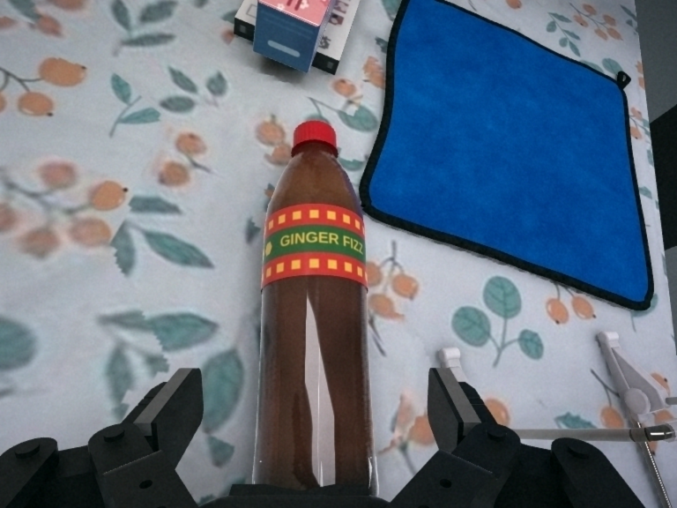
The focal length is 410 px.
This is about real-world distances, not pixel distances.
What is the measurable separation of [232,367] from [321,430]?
3.32 inches

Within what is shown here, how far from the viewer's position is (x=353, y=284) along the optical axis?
22.6 cm

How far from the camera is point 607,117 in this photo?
0.45 metres

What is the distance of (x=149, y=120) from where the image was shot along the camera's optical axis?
0.982ft

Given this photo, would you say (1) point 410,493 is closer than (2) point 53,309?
Yes

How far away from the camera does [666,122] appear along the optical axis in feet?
2.10

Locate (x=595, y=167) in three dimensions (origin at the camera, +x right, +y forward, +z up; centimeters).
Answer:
(26.1, 41.2, 8.8)

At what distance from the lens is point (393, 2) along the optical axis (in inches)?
17.14

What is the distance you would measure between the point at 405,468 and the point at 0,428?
0.737 feet

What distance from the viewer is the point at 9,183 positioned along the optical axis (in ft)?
0.84

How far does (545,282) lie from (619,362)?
79 mm

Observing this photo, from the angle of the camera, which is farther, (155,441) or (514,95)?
(514,95)

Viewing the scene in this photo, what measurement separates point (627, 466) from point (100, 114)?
0.46 m

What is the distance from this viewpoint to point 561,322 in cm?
33.1

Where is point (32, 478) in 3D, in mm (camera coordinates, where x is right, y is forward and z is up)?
(-70, 92, -51)

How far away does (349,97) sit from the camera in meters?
0.36

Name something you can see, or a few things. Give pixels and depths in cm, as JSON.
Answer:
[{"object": "silver wire stand", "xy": [632, 376], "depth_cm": 30.7}, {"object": "soda bottle", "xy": [306, 431], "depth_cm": 18.8}, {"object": "blue towel", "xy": [459, 174], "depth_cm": 35.6}]

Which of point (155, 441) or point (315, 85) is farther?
point (315, 85)
